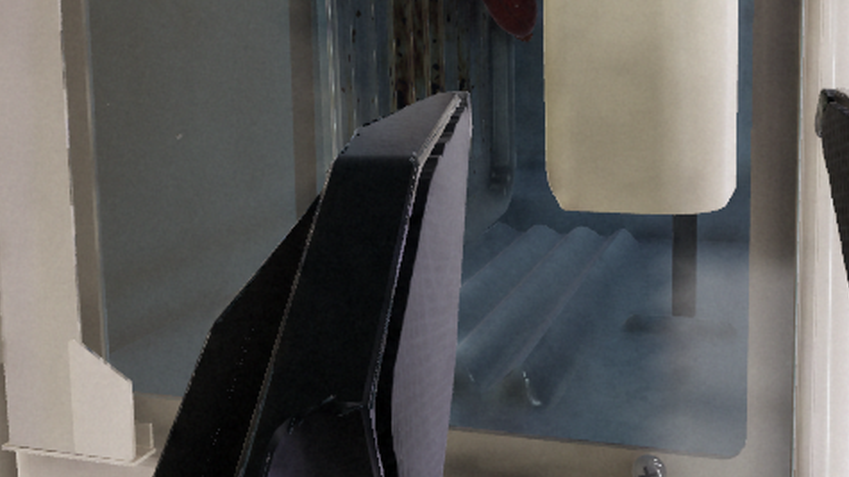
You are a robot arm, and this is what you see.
Suppose you drive the end effector forward by 1 in. Would you still come up short of the spot at (0,474)? (Y/N)
Y.

Left of the end effector or right of it, where's the spot at (0,474)?
left

